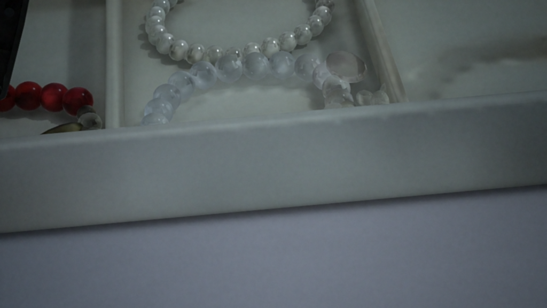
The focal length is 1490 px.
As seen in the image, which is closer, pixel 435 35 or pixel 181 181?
pixel 181 181

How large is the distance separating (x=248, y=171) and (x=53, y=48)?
10.7 centimetres

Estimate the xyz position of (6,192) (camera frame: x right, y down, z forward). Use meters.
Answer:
(-0.068, 0.010, 0.380)

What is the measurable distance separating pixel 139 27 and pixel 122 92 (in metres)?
0.050

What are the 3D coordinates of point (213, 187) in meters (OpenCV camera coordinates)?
(-0.015, 0.009, 0.383)

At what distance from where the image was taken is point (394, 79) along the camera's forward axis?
0.397 meters

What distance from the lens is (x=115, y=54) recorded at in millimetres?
419

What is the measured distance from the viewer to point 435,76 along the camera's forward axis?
43.2cm

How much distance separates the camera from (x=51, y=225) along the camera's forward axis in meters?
0.386

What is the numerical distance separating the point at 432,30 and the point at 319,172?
0.300 ft

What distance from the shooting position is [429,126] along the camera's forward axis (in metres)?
0.378

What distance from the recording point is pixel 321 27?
454 millimetres

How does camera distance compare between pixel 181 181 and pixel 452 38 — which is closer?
pixel 181 181

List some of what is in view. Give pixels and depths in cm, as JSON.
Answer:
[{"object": "clear bead bracelet", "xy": [285, 65], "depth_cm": 43.1}]

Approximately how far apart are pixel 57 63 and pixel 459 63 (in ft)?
0.399

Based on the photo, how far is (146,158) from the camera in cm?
37.8

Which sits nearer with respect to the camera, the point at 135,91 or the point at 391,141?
the point at 391,141

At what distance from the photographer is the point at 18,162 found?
0.376 m
